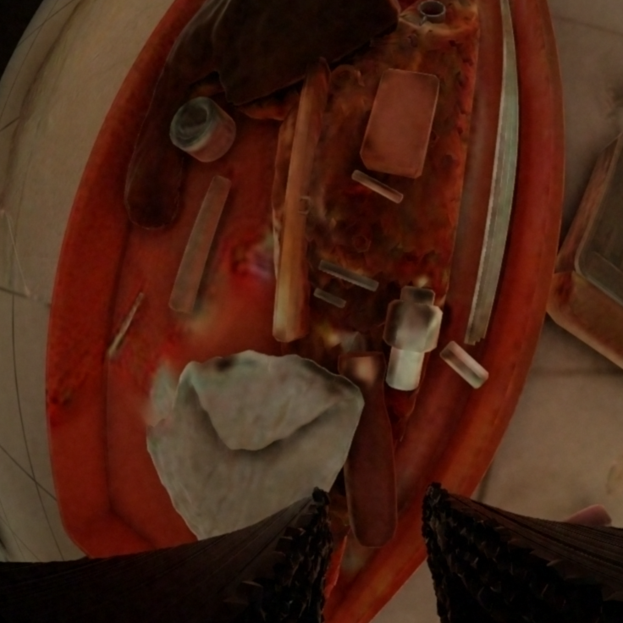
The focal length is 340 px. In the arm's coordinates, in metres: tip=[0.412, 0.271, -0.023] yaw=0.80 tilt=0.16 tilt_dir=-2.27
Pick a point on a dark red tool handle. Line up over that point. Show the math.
Dark red tool handle: at (372, 491)
Spot straight below the gripper: (395, 424)
Error right in the image ≈ -0.006 m
Error up in the image ≈ -0.020 m
Image right, in the arm's axes = (cos(yaw), sin(yaw)) = (cos(0.80), sin(0.80)) = (0.697, 0.717)
Image up, in the arm's axes = (-sin(yaw), cos(yaw)) = (-0.717, 0.697)
Move = error right × image right + error up × image up = -0.006 × (0.697, 0.717) + (-0.020) × (-0.717, 0.697) = (0.010, -0.018) m
Target = tip + move = (0.412, 0.271) + (0.010, -0.018) = (0.422, 0.253) m
Distance to move = √(0.010² + (-0.018)²) = 0.021 m
Lined up to begin with (within 0.02 m)? 0.021 ≥ 0.02, so no
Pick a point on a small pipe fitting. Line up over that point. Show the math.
Small pipe fitting: at (413, 321)
Spot straight below the gripper: (395, 424)
Error right in the image ≈ 0.007 m
Error up in the image ≈ 0.044 m
Image right, in the arm's axes = (cos(yaw), sin(yaw)) = (cos(0.80), sin(0.80)) = (0.697, 0.717)
Image up, in the arm's axes = (-sin(yaw), cos(yaw)) = (-0.717, 0.697)
Move = error right × image right + error up × image up = 0.007 × (0.697, 0.717) + 0.044 × (-0.717, 0.697) = (-0.027, 0.036) m
Target = tip + move = (0.412, 0.271) + (-0.027, 0.036) = (0.385, 0.307) m
Distance to move = √((-0.027)² + 0.036²) = 0.045 m
Lined up to begin with (within 0.02 m)? 0.045 ≥ 0.02, so no
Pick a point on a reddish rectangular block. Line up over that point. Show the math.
Reddish rectangular block: at (408, 100)
Spot straight below the gripper: (395, 424)
Error right in the image ≈ 0.007 m
Error up in the image ≈ 0.123 m
Image right, in the arm's axes = (cos(yaw), sin(yaw)) = (cos(0.80), sin(0.80)) = (0.697, 0.717)
Image up, in the arm's axes = (-sin(yaw), cos(yaw)) = (-0.717, 0.697)
Move = error right × image right + error up × image up = 0.007 × (0.697, 0.717) + 0.123 × (-0.717, 0.697) = (-0.083, 0.091) m
Target = tip + move = (0.412, 0.271) + (-0.083, 0.091) = (0.329, 0.362) m
Distance to move = √((-0.083)² + 0.091²) = 0.123 m
Lined up to begin with (within 0.02 m)? 0.123 ≥ 0.02, so no
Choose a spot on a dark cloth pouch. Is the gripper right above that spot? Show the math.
Dark cloth pouch: at (283, 3)
Spot straight below the gripper: (395, 424)
Error right in the image ≈ -0.038 m
Error up in the image ≈ 0.167 m
Image right, in the arm's axes = (cos(yaw), sin(yaw)) = (cos(0.80), sin(0.80)) = (0.697, 0.717)
Image up, in the arm's axes = (-sin(yaw), cos(yaw)) = (-0.717, 0.697)
Move = error right × image right + error up × image up = -0.038 × (0.697, 0.717) + 0.167 × (-0.717, 0.697) = (-0.146, 0.089) m
Target = tip + move = (0.412, 0.271) + (-0.146, 0.089) = (0.266, 0.360) m
Distance to move = √((-0.146)² + 0.089²) = 0.171 m
Lined up (within 0.02 m)? 0.171 ≥ 0.02, so no
